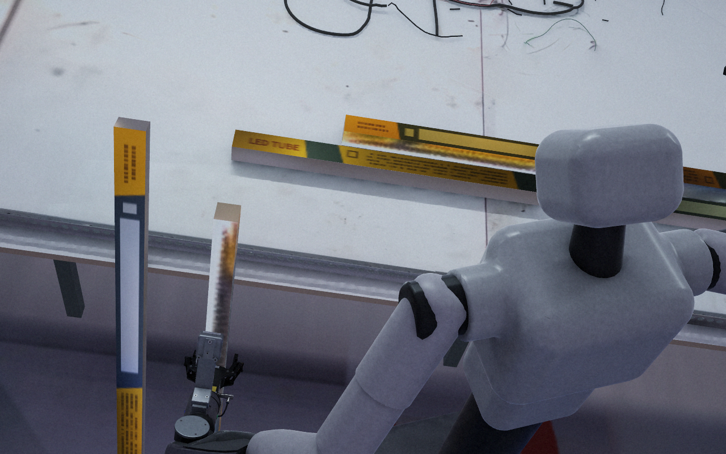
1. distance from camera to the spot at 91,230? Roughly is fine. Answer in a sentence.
Measured from the camera, the spot at 91,230 is 1.6 m away.
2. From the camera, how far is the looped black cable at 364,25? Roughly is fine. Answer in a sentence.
From where the picture was taken, the looped black cable at 364,25 is about 2.1 m away.
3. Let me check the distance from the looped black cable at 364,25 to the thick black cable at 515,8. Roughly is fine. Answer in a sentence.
The vector from the looped black cable at 364,25 to the thick black cable at 515,8 has a length of 0.4 m.
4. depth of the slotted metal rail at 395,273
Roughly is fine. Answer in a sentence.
The slotted metal rail at 395,273 is at a depth of 1.7 m.
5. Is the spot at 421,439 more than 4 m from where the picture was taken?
Nope.
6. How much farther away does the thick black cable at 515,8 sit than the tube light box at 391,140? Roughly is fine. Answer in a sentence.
Subtracting the depth of the tube light box at 391,140 from that of the thick black cable at 515,8 gives 0.4 m.
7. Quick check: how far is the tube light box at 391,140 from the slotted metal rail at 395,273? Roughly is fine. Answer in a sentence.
The 3D distance between the tube light box at 391,140 and the slotted metal rail at 395,273 comes to 0.3 m.
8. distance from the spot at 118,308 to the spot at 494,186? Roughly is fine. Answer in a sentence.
The 3D distance between the spot at 118,308 and the spot at 494,186 comes to 0.8 m.
